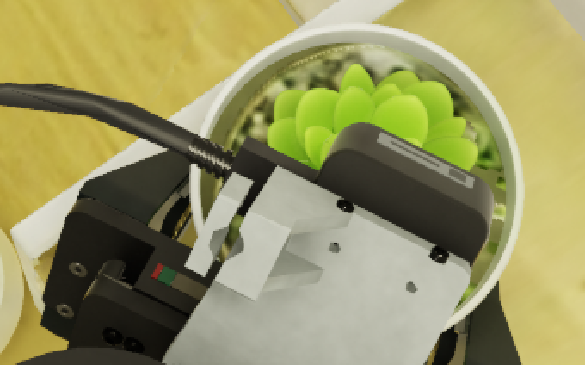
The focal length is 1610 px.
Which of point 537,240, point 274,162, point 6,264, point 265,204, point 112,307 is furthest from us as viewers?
point 6,264

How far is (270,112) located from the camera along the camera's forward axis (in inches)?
17.91

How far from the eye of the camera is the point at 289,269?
1.193 ft

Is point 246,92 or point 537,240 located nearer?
point 246,92

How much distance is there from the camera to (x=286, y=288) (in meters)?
0.375

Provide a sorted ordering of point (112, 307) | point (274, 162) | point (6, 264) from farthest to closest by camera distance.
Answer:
1. point (6, 264)
2. point (112, 307)
3. point (274, 162)

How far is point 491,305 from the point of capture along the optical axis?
1.499 ft

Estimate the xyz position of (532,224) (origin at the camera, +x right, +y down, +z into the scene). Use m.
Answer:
(0.080, 0.014, 0.534)

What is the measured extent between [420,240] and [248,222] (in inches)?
1.79

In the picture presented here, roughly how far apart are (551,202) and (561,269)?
23 mm

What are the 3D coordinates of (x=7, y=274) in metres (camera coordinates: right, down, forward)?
(-0.139, 0.045, 0.784)

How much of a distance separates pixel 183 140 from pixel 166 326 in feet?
0.171

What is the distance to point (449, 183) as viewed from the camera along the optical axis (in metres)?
0.375

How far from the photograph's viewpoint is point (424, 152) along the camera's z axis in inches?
15.17

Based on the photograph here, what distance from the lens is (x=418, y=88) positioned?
44.1cm

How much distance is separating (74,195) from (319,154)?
0.106m

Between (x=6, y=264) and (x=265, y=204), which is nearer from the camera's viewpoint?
(x=265, y=204)

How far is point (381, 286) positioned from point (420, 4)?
0.631 feet

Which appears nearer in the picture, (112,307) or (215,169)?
(215,169)

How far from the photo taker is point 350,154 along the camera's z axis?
0.368 meters

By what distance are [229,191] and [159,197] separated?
3.50 inches

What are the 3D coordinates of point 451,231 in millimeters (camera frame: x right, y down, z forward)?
(37, 11, 370)

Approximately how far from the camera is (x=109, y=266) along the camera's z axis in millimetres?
414
